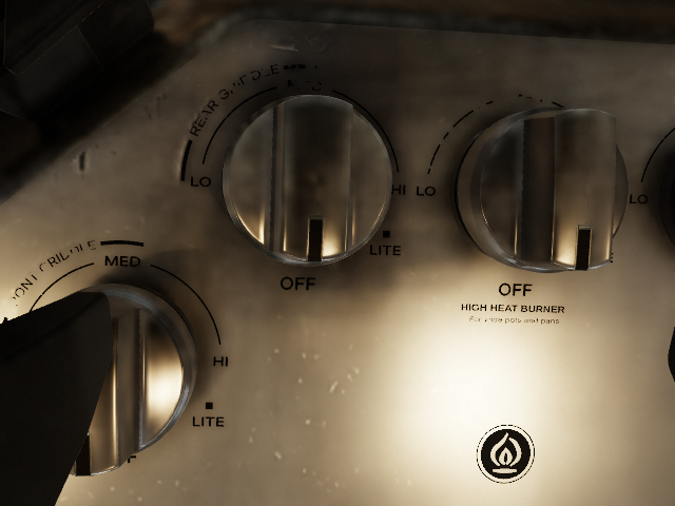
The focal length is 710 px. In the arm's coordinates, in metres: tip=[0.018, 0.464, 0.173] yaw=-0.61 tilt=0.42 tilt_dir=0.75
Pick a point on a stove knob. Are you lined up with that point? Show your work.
Stove knob: at (560, 181)
Spot straight below the gripper: (337, 297)
Gap right in the picture ≈ 0.046 m
Gap up in the picture ≈ 0.030 m
Picture right, in the arm's axes = (cos(yaw), sin(yaw)) = (cos(-0.61), sin(-0.61)) = (0.820, -0.573)
Picture up, in the arm's axes = (-sin(yaw), cos(yaw)) = (0.573, 0.820)
Move = gap right · picture right + gap up · picture up = 0.046 · (0.820, -0.573) + 0.030 · (0.573, 0.820) = (0.055, -0.002) m
Target = tip + move = (0.018, 0.464) + (0.055, -0.002) = (0.073, 0.462) m
Length of the move = √(0.055² + (-0.002)²) = 0.055 m
Lined up (within 0.02 m)? 0.055 ≥ 0.02, so no
